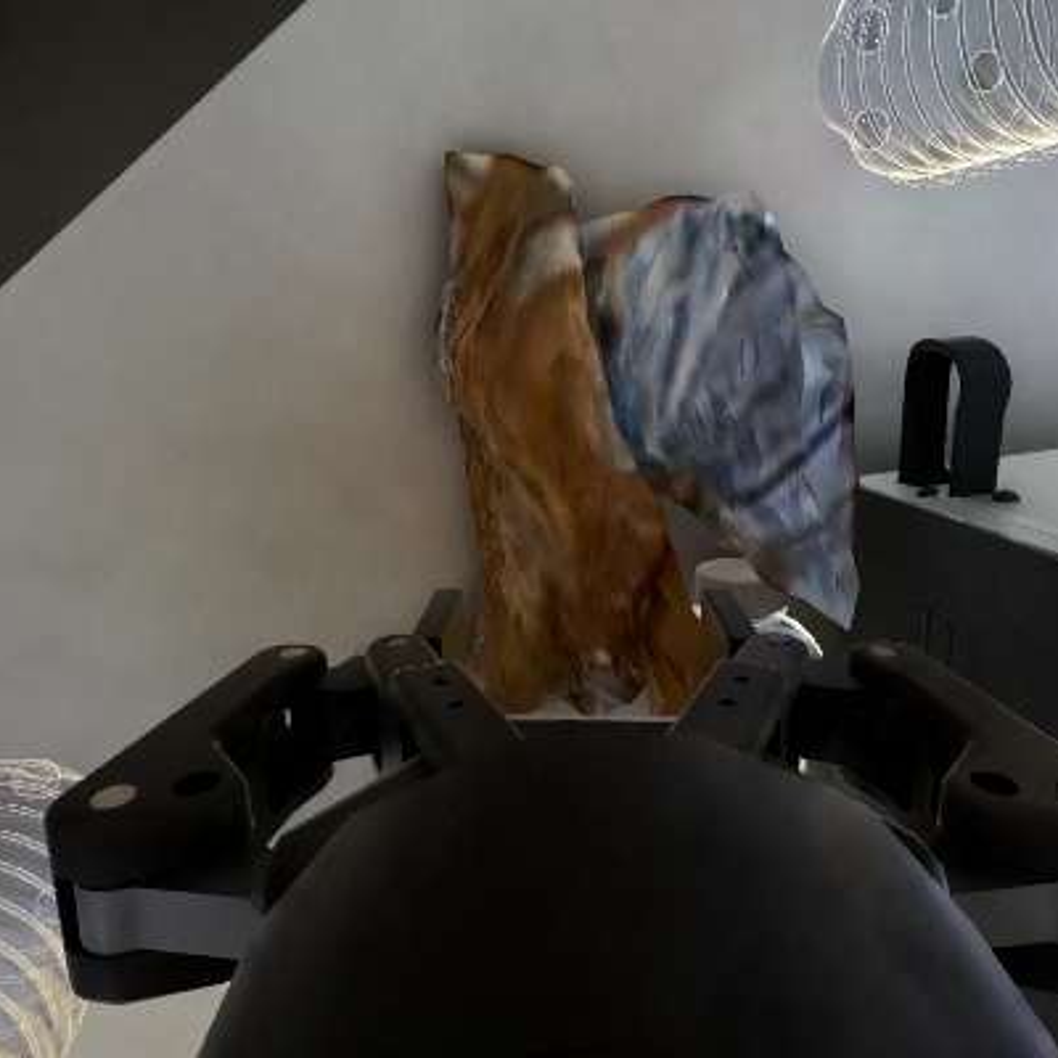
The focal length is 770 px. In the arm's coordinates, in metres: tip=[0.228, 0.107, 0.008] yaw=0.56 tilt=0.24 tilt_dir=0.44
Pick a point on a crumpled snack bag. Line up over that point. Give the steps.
Crumpled snack bag: pixel (673, 316)
Where the gripper would land: (569, 599)
Gap right in the image ≈ 0.024 m
Gap up in the image ≈ 0.076 m
Image right, in the arm's axes = (cos(yaw), sin(yaw)) = (cos(0.56), sin(0.56)) = (0.847, 0.531)
Image up, in the arm's axes = (-sin(yaw), cos(yaw)) = (-0.531, 0.847)
Move = gap right × image right + gap up × image up = 0.024 × (0.847, 0.531) + 0.076 × (-0.531, 0.847) = (-0.020, 0.077) m
Goal = tip + move = (0.228, 0.107) + (-0.020, 0.077) = (0.208, 0.184) m
Distance to move = √((-0.020)² + 0.077²) = 0.080 m
Lined up already (within 0.02 m)? 0.080 ≥ 0.02, so no
